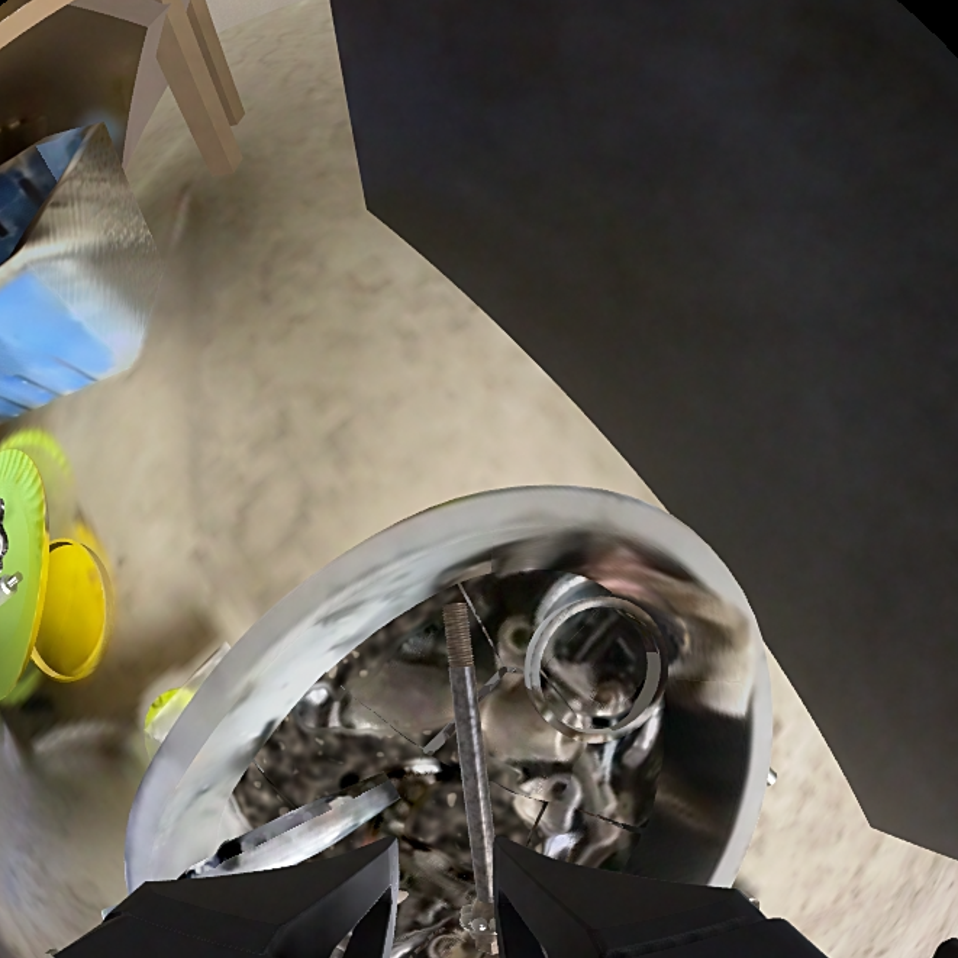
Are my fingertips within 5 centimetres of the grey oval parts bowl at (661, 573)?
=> No.
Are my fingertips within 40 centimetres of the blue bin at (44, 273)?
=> Yes.
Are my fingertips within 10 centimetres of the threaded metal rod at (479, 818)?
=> Yes.
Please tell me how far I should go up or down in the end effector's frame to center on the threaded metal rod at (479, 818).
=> 1.5 centimetres down.
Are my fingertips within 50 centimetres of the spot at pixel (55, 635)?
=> Yes.
